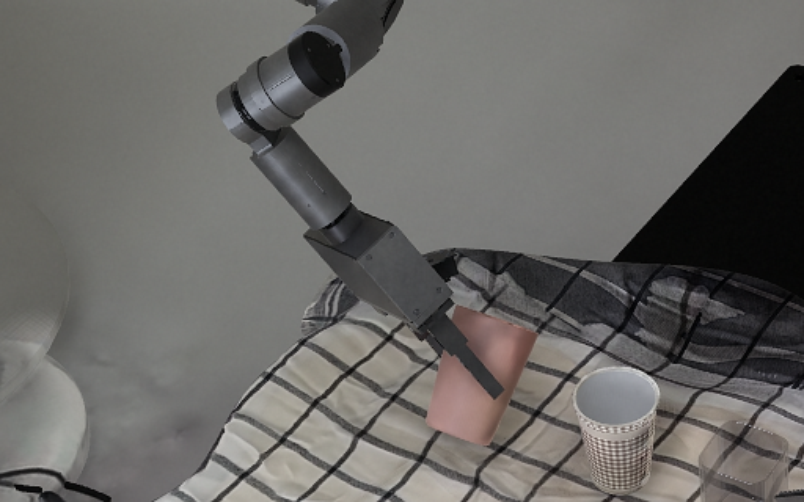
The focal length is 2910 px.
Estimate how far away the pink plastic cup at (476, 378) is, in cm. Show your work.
True size ~ 10.6 cm
Endpoints: (457, 437), (497, 318)
Size in pixels = sqrt((497 - 457)**2 + (437 - 318)**2) = 126 px
Distance from the camera = focal length * true size / size in pixels = 2910 * 10.6 / 126 = 244.8 cm
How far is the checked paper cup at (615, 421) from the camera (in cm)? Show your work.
True size ~ 10.8 cm
Endpoints: (615, 367), (615, 494)
Size in pixels = 494 - 367 = 127 px
Distance from the camera = focal length * true size / size in pixels = 2910 * 10.8 / 127 = 247.5 cm
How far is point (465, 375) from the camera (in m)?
2.453
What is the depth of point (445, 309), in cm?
240.2
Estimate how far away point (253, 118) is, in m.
2.359
